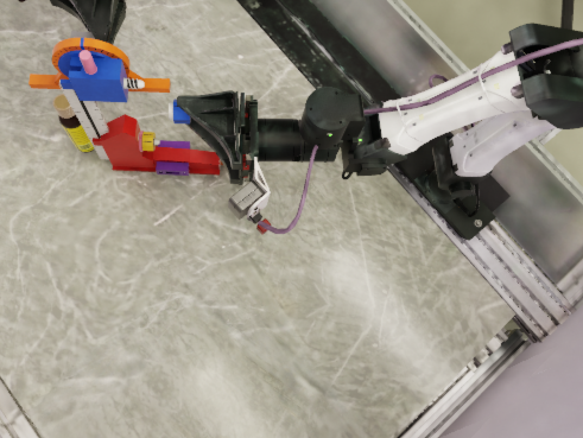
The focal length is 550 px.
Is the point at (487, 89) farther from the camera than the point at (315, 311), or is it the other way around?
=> point at (315, 311)
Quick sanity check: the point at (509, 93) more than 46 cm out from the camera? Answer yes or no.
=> Yes
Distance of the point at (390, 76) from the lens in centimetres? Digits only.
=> 105.5
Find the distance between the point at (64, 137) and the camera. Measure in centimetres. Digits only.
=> 95.1
